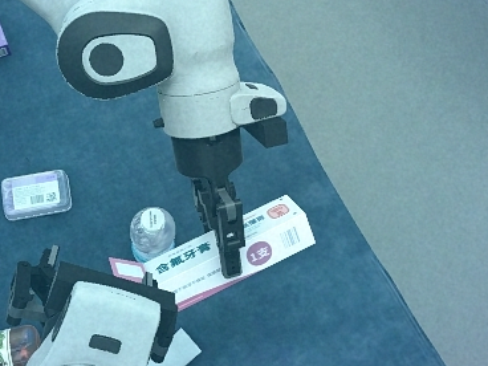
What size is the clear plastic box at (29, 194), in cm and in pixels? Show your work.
Real size: about 9.5 cm
Edges: (2, 199), (68, 188)
Apparent size = sqrt((68 - 2)^2 + (199 - 188)^2) = 67 px
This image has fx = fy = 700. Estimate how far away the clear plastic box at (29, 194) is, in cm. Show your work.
Distance from the camera = focal length * real size / apparent size = 700 * 9.5 / 67 = 99.3 cm
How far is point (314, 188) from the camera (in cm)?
110.7
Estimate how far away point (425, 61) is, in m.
2.099
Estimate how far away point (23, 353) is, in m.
0.904
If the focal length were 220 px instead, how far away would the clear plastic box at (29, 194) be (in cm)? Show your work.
Distance from the camera = focal length * real size / apparent size = 220 * 9.5 / 67 = 31.2 cm
